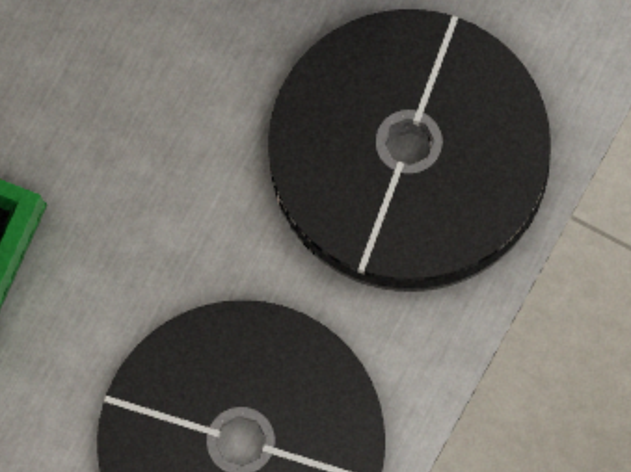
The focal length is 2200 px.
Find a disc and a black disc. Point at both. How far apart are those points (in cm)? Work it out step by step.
Disc: pixel (436, 287), depth: about 108.3 cm
Black disc: pixel (196, 381), depth: about 107.5 cm
Offset across the image: about 12.7 cm
Depth offset = 108.3 - 107.5 = 0.8 cm
Straight-line distance = sqrt(offset across the image^2 + depth offset^2) = sqrt(12.7^2 + 0.8^2) = 12.7 cm
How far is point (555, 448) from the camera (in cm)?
203.6
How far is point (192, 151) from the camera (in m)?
1.113
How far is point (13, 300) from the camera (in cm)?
109.8
